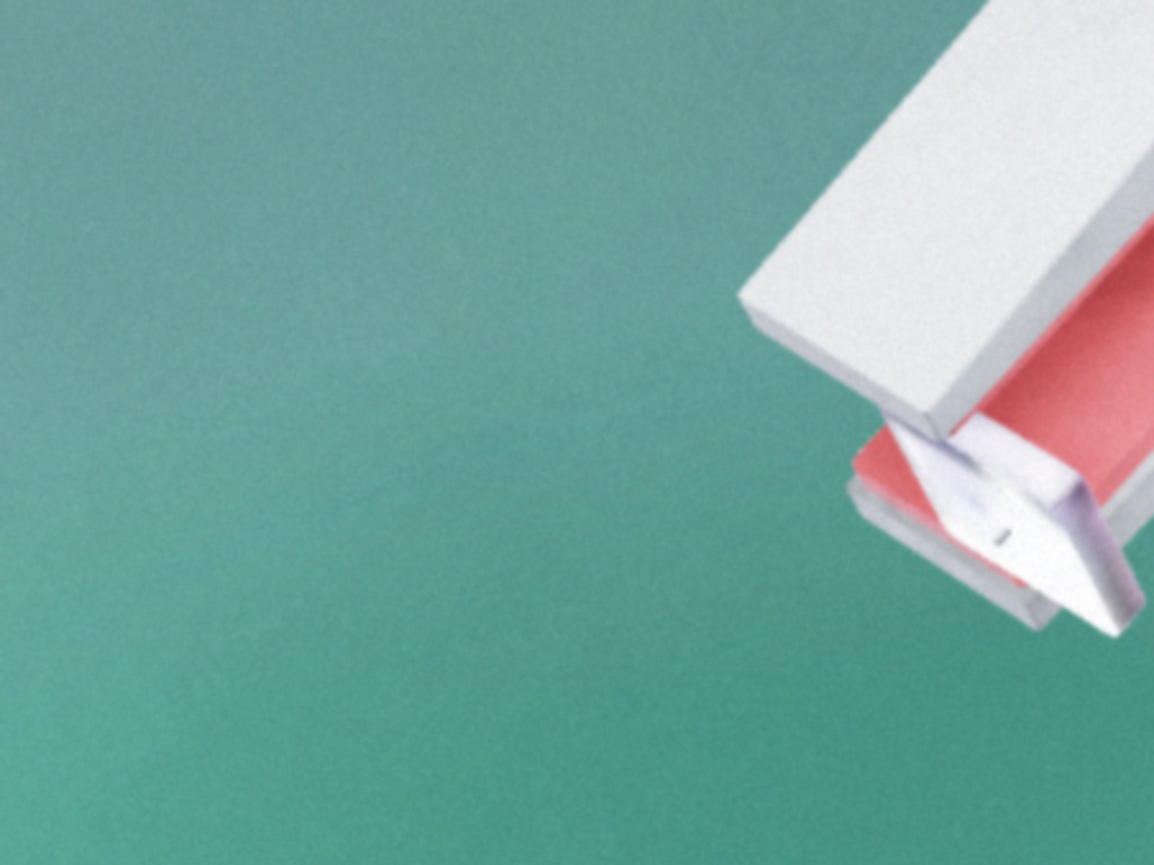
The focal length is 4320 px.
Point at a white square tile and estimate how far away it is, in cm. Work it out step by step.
Location: (1009, 472)
Opposite edges: (885, 422), (1135, 579)
Size in the image = √((1135 - 885)² + (579 - 422)²) = 295 px
Physical size ≈ 2.5 cm
Distance = focal length × physical size / size in the image = 4320 × 2.5 / 295 = 36.6 cm
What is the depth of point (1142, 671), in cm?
202.4
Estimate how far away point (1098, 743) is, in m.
1.974
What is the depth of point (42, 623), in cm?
206.1
